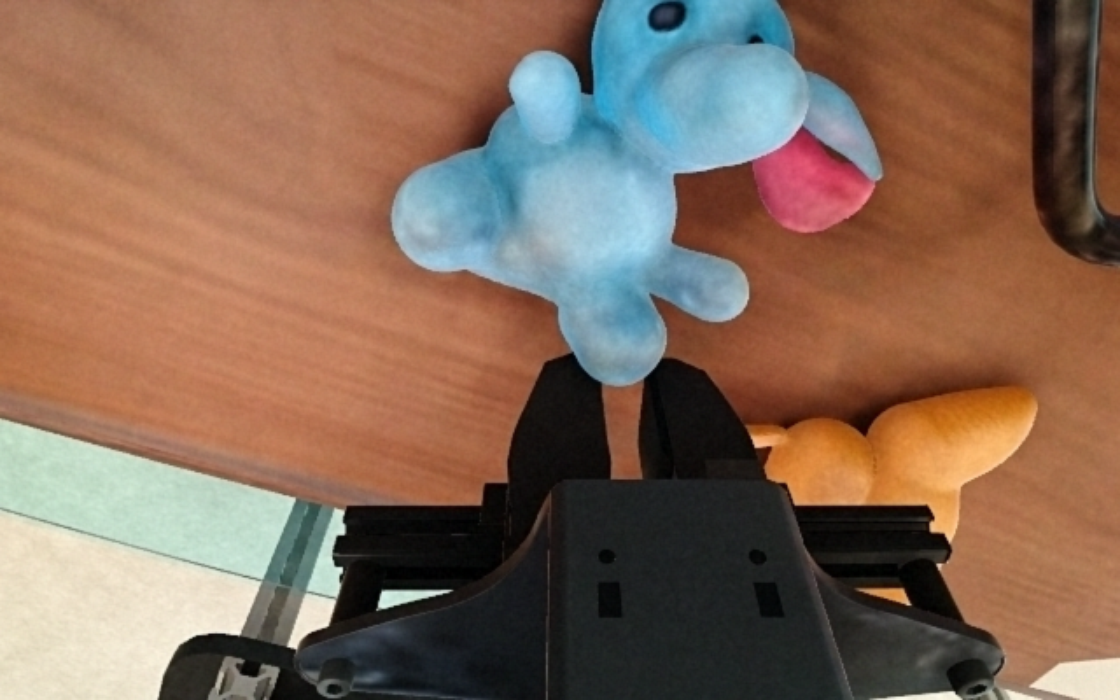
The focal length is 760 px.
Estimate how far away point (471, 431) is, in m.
0.191
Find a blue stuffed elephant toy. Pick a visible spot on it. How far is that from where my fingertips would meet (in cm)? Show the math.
Where the fingertips would meet: at (618, 395), depth: about 16.3 cm
Blue stuffed elephant toy: at (580, 216), depth: about 12.6 cm
Forward = object depth - fingertip depth = 12.6 - 16.3 = -3.7 cm
Right of the fingertips: about -0.9 cm
Down from the fingertips: about -3.2 cm
Straight-line distance = sqrt(forward^2 + right^2 + down^2) = sqrt((-3.7)^2 + (-0.9)^2 + (-3.2)^2) = 5.0 cm
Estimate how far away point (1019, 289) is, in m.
0.173
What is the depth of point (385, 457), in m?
0.195
